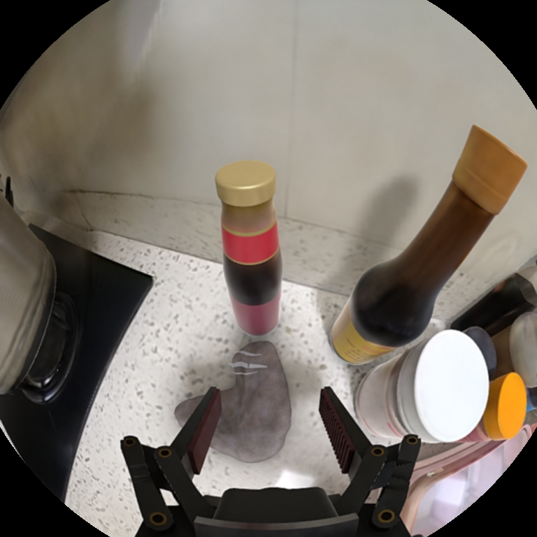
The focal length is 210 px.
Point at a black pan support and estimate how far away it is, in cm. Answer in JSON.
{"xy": [61, 321], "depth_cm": 19.8}
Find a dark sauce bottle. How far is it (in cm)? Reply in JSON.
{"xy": [407, 297], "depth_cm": 11.9}
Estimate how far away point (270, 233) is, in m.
0.128
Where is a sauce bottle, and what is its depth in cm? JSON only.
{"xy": [256, 266], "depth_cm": 14.1}
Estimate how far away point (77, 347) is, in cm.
21.0
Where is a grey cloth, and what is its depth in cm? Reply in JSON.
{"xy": [261, 403], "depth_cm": 17.9}
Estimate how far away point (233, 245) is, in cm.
13.0
